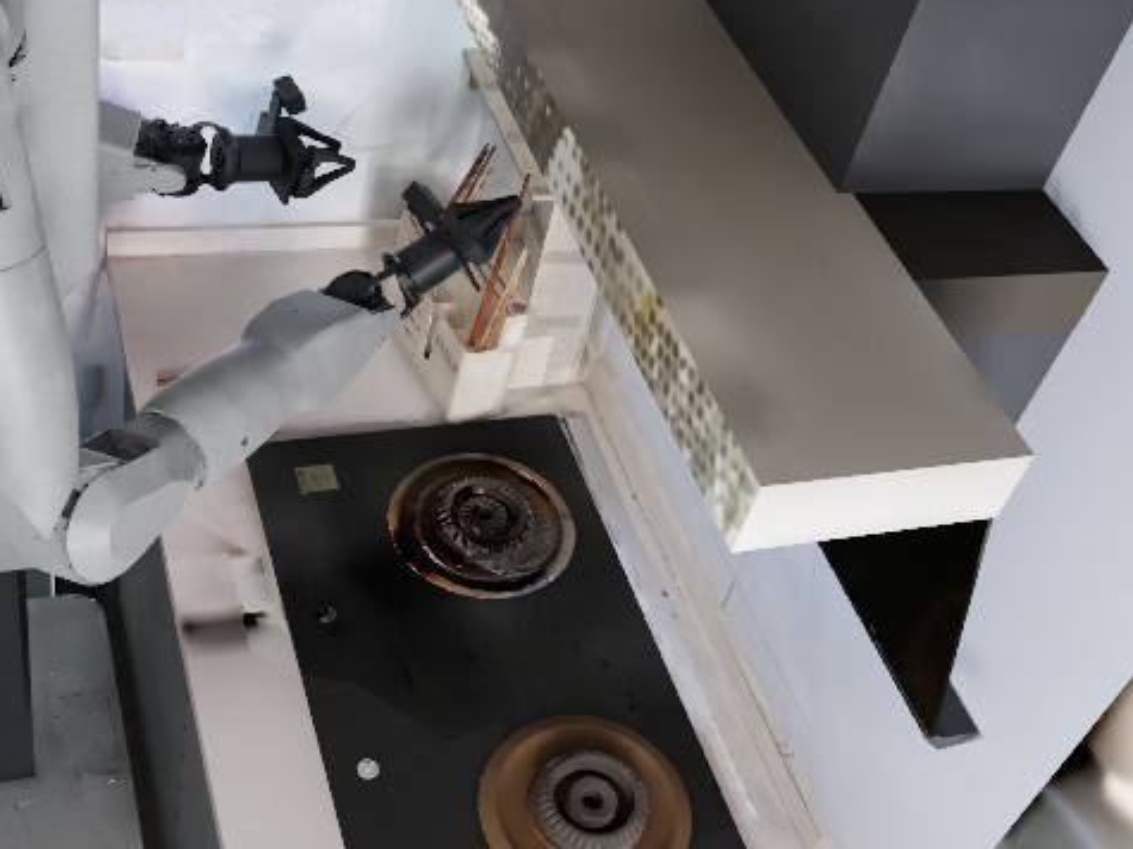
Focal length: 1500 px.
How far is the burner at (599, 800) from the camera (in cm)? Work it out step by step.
Real span ~ 11.5 cm
Edges: (534, 800), (645, 800)
Span in the image = 645 - 534 = 111 px
Depth = focal length * real span / span in the image = 1500 * 11.5 / 111 = 155.4 cm
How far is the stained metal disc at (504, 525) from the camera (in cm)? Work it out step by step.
Real span ~ 22.4 cm
Edges: (388, 525), (574, 525)
Span in the image = 574 - 388 = 186 px
Depth = focal length * real span / span in the image = 1500 * 22.4 / 186 = 180.6 cm
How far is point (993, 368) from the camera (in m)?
1.18
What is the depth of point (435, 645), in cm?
166.1
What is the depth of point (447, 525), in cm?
175.0
